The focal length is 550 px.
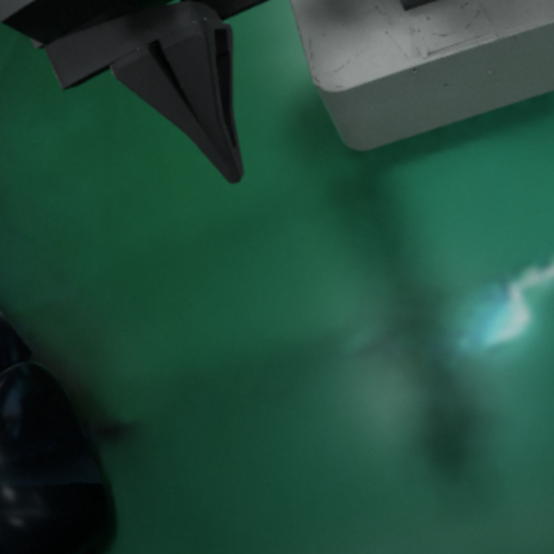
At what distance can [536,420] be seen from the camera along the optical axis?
31.41 inches

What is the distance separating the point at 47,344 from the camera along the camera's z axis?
47.07 inches

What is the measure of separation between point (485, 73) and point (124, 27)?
2.557ft

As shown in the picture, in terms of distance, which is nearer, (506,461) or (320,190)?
(506,461)

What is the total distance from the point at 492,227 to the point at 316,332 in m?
0.37

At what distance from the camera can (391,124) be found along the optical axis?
928mm

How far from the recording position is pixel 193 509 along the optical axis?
94.9 centimetres

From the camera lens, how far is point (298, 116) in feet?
3.78

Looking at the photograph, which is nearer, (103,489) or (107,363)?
(103,489)

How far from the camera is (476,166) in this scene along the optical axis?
96.9 cm

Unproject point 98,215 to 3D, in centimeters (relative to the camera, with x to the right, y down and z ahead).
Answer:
(-42.8, -14.4, 126.9)

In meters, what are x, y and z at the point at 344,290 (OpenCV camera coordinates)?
(0.122, 0.025, 0.989)

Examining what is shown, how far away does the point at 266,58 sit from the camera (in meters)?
1.24

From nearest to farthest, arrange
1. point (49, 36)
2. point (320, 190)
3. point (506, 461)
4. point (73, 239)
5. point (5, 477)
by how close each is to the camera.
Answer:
1. point (49, 36)
2. point (506, 461)
3. point (5, 477)
4. point (320, 190)
5. point (73, 239)

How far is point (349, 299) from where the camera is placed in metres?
0.98

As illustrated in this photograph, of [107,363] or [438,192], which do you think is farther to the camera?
[107,363]

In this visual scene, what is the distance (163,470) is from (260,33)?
103.1 centimetres

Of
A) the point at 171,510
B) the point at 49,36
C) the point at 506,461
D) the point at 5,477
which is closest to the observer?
the point at 49,36

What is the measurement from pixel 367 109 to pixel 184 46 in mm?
724

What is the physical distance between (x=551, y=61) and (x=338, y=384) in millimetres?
666

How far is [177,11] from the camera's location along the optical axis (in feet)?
0.66

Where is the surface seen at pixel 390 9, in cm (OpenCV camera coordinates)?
(20.1, -44.9, 84.9)

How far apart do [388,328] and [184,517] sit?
0.50m
